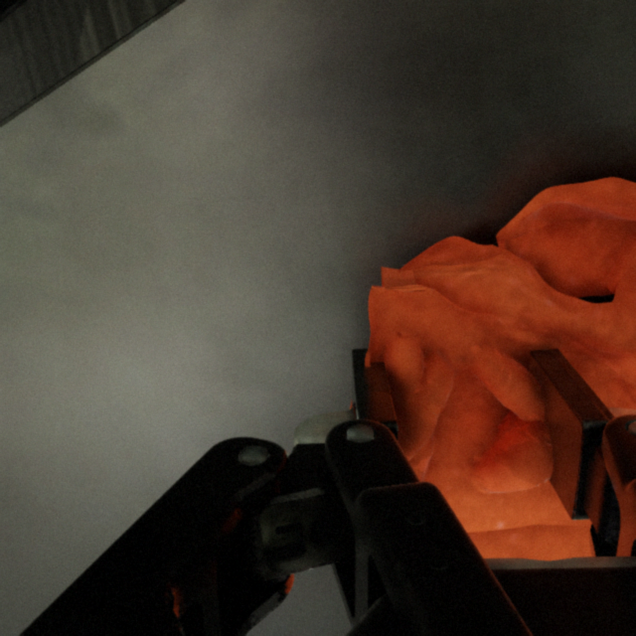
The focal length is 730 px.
[request] Taking pixel x=94, y=61 as the closer one, how much farther is pixel x=158, y=416? Measure in centimetres. Number only.
[reply] 3
[request] Taking pixel x=370, y=602 as the closer one, how much farther is pixel x=606, y=347? Measure in centimetres. Number only.
[reply] 6
[request] Taking pixel x=594, y=579 as the closer one, how much farther is pixel x=194, y=237? Measure in centimetres. Number only.
[reply] 8
[request] what's the real distance pixel x=370, y=602 to pixel x=194, y=237
Measure in centimetres. Number only.
[reply] 10
[request] Tell me the distance from the viewpoint to pixel x=486, y=110. Measure in centimetres. Number only.
[reply] 17
[request] How far apart, point to point, are pixel x=94, y=61 and pixel x=606, y=347? Measure in centimetres. Number only.
[reply] 13
